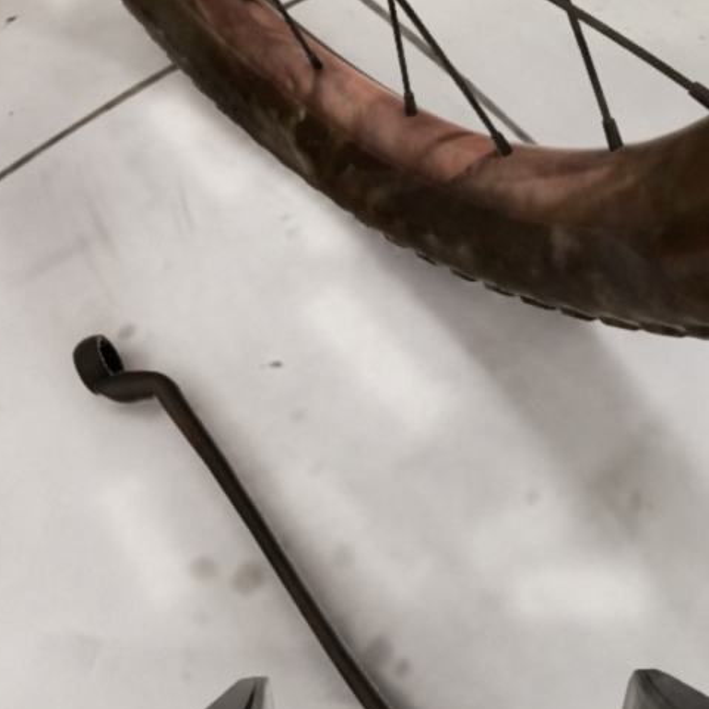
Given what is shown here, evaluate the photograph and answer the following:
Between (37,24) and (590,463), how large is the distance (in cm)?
33.7

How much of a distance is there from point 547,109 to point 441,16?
7.2 cm

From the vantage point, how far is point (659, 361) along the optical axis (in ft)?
0.88

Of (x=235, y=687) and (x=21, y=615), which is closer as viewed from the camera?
(x=235, y=687)

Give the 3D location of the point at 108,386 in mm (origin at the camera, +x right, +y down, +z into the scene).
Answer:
(-83, 11, 254)

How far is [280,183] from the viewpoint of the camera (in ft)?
1.00

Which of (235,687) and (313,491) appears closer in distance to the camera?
(235,687)

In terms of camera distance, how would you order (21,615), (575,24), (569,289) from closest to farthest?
(575,24)
(569,289)
(21,615)

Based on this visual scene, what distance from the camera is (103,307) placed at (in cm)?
28.7

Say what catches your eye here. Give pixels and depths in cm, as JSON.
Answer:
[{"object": "black ring wrench", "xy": [99, 372], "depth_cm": 25.5}]

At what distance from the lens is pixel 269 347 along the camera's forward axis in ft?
0.91

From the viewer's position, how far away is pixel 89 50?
0.34 m

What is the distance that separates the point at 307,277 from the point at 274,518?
0.295 feet

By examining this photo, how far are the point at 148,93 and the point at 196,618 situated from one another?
22.6 cm

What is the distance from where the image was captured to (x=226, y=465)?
0.24 meters

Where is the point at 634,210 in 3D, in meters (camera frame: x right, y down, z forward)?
(0.066, -0.035, 0.175)

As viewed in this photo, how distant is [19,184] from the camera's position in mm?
314

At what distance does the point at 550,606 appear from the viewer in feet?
0.78
